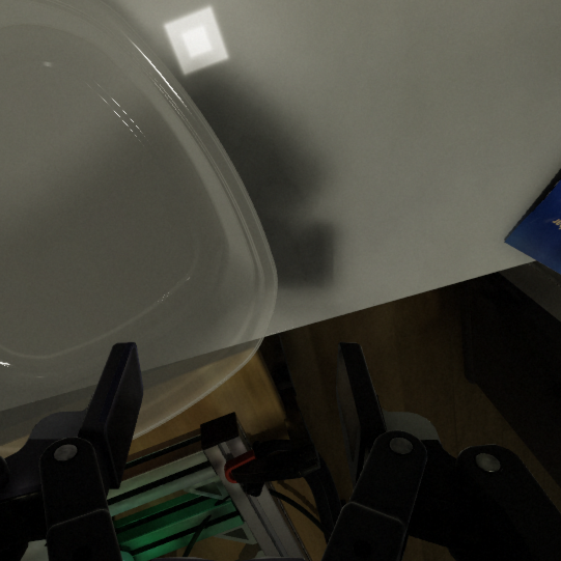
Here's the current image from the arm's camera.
Is the spot at <306, 166> at a shallower depth than the spot at <463, 362>? Yes
Given the spot at <456, 131> and the spot at <293, 370>, return the one farther from the camera. spot at <293, 370>
Which is farther away in this picture, the spot at <316, 472> or the spot at <531, 391>? spot at <531, 391>
Can you tell how far the spot at <503, 345> is from the camera? I need it in inches. Number only. 49
If you stretched a string from the spot at <531, 391> straight to the spot at <293, 370>, how long would it be? I need it in inches. Number only. 22
